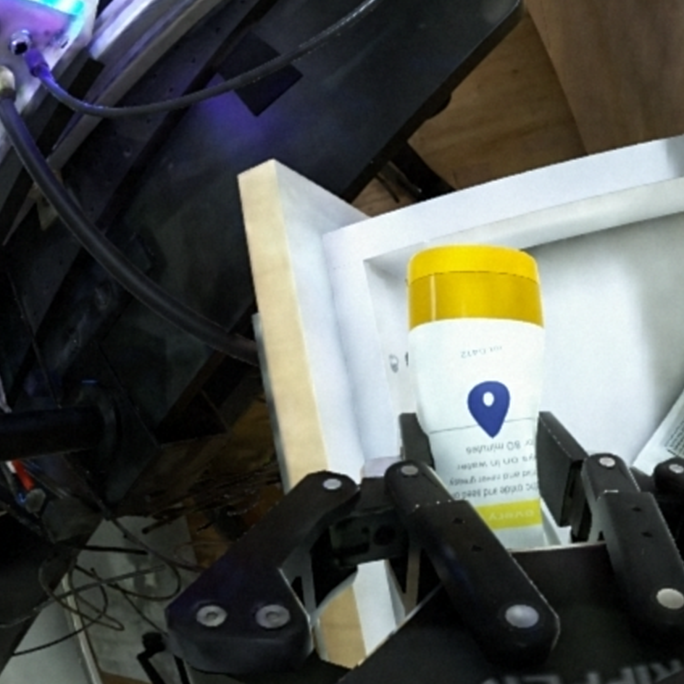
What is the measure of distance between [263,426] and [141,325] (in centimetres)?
82.9

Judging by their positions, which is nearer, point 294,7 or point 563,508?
point 563,508

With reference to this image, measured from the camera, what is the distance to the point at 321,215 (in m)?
0.23

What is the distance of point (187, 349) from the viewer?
310mm

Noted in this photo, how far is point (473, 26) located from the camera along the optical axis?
23.8 cm

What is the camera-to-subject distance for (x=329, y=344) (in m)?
0.20

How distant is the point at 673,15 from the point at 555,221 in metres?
0.15

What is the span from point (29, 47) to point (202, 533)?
1161 millimetres

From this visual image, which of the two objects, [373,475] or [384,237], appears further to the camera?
[384,237]

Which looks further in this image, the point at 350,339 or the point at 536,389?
the point at 350,339

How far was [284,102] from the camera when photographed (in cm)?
28.6

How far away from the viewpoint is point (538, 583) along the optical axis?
0.08 metres

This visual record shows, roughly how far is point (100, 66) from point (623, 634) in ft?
1.25

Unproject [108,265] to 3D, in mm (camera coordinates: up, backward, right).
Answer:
(45, -278, -133)

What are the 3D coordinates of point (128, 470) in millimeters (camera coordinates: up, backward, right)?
(-85, -327, -145)

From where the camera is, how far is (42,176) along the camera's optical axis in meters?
0.28

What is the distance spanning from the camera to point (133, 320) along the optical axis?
333mm
